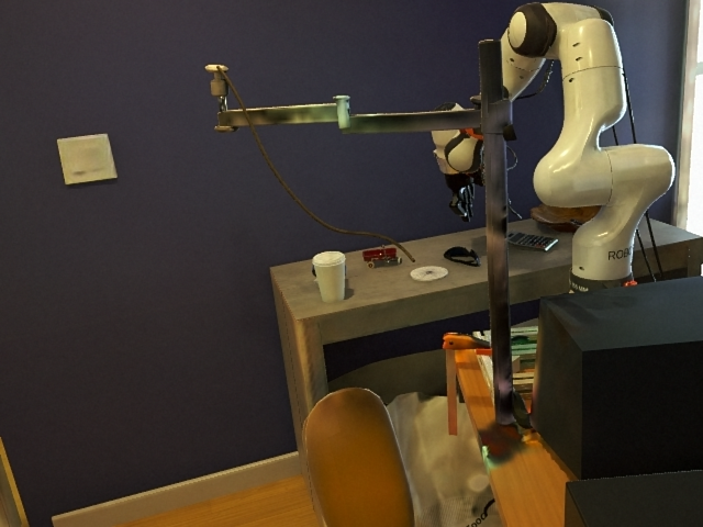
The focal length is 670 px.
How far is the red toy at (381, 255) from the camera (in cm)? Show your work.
Actual span: about 9.6 cm
Edge pixels: (363, 258), (396, 253)
Apparent span = sqrt((396 - 363)^2 + (258 - 253)^2) = 33 px
Distance = focal length * actual span / apparent span = 670 * 9.6 / 33 = 194.9 cm
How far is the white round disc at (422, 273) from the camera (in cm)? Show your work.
Actual span: about 10.3 cm
Edge pixels: (410, 273), (447, 273)
Apparent span = 447 - 410 = 37 px
Distance = focal length * actual span / apparent span = 670 * 10.3 / 37 = 186.5 cm
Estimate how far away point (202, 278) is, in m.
2.026
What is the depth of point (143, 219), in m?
1.924
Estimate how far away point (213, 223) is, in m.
1.988
